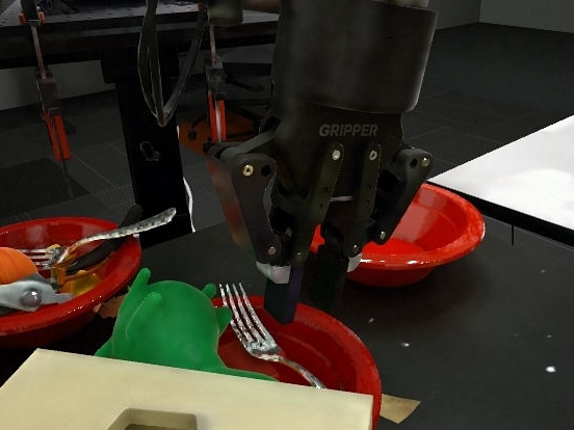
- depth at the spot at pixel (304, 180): 290 millimeters.
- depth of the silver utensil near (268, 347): 379 millimeters.
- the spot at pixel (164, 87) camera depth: 801 millimeters.
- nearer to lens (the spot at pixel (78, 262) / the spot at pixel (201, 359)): The spot at pixel (201, 359).
